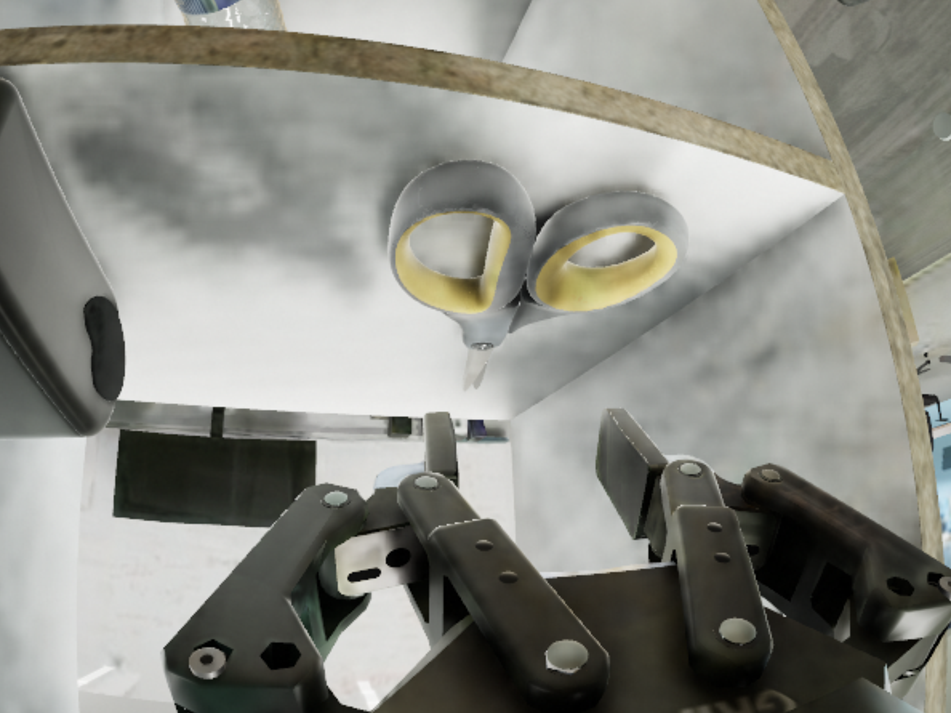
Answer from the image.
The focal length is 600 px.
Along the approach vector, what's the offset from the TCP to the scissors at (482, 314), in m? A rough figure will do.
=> 0.04 metres
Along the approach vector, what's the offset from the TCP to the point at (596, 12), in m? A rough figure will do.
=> 0.19 metres
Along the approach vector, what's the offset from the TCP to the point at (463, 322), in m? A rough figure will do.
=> 0.05 metres
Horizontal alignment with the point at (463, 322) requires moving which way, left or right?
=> Left
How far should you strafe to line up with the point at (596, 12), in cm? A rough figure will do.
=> Right 7 centimetres
